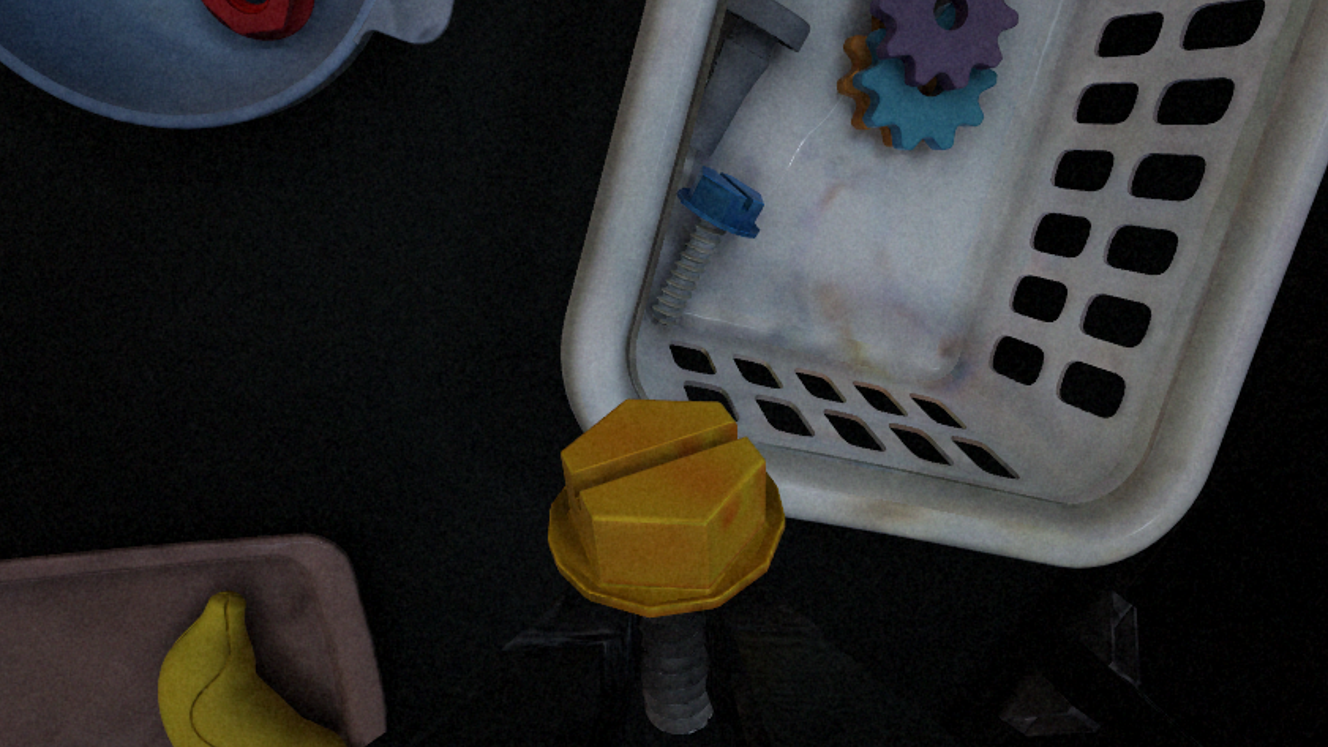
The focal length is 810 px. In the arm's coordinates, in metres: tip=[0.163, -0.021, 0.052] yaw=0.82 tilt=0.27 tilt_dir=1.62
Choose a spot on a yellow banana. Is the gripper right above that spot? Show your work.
Yellow banana: pixel (213, 687)
Going straight down, the gripper lands at: (622, 422)
Gap right in the image ~ -0.137 m
Gap up in the image ~ -0.118 m
Image right, in the arm's axes = (cos(yaw), sin(yaw)) = (cos(0.82), sin(0.82)) = (0.682, 0.731)
Image up, in the arm's axes = (-sin(yaw), cos(yaw)) = (-0.731, 0.682)
Move = gap right * image right + gap up * image up = -0.137 * (0.682, 0.731) + (-0.118) * (-0.731, 0.682) = (-0.007, -0.181) m
New position = tip + move = (0.163, -0.021) + (-0.007, -0.181) = (0.156, -0.202) m
Length of the move = sqrt((-0.007)**2 + (-0.181)**2) = 0.181 m
Lined up (within 0.02 m)? 0.181 >= 0.02, so no
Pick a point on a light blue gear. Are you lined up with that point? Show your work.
Light blue gear: pixel (888, 98)
Going straight down, the gripper lands at: (622, 422)
Gap right in the image ~ 0.109 m
Gap up in the image ~ 0.087 m
Image right, in the arm's axes = (cos(yaw), sin(yaw)) = (cos(0.82), sin(0.82)) = (0.682, 0.731)
Image up, in the arm's axes = (-sin(yaw), cos(yaw)) = (-0.731, 0.682)
Move = gap right * image right + gap up * image up = 0.109 * (0.682, 0.731) + 0.087 * (-0.731, 0.682) = (0.011, 0.139) m
New position = tip + move = (0.163, -0.021) + (0.011, 0.139) = (0.174, 0.118) m
Length of the move = sqrt(0.011**2 + 0.139**2) = 0.139 m
Lined up (within 0.02 m)? 0.139 >= 0.02, so no
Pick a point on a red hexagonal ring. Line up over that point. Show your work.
Red hexagonal ring: pixel (288, 7)
Going straight down, the gripper lands at: (622, 422)
Gap right in the image ~ -0.093 m
Gap up in the image ~ 0.111 m
Image right, in the arm's axes = (cos(yaw), sin(yaw)) = (cos(0.82), sin(0.82)) = (0.682, 0.731)
Image up, in the arm's axes = (-sin(yaw), cos(yaw)) = (-0.731, 0.682)
Move = gap right * image right + gap up * image up = -0.093 * (0.682, 0.731) + 0.111 * (-0.731, 0.682) = (-0.145, 0.008) m
New position = tip + move = (0.163, -0.021) + (-0.145, 0.008) = (0.018, -0.013) m
Length of the move = sqrt((-0.145)**2 + 0.008**2) = 0.145 m
Lined up before the move (within 0.02 m)? 0.145 >= 0.02, so no
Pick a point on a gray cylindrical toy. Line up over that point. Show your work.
Gray cylindrical toy: pixel (769, 29)
Going straight down, the gripper lands at: (622, 422)
Gap right in the image ~ 0.060 m
Gap up in the image ~ 0.108 m
Image right, in the arm's axes = (cos(yaw), sin(yaw)) = (cos(0.82), sin(0.82)) = (0.682, 0.731)
Image up, in the arm's axes = (-sin(yaw), cos(yaw)) = (-0.731, 0.682)
Move = gap right * image right + gap up * image up = 0.060 * (0.682, 0.731) + 0.108 * (-0.731, 0.682) = (-0.038, 0.118) m
New position = tip + move = (0.163, -0.021) + (-0.038, 0.118) = (0.125, 0.097) m
Length of the move = sqrt((-0.038)**2 + 0.118**2) = 0.124 m
Lined up before the move (within 0.02 m)? 0.124 >= 0.02, so no
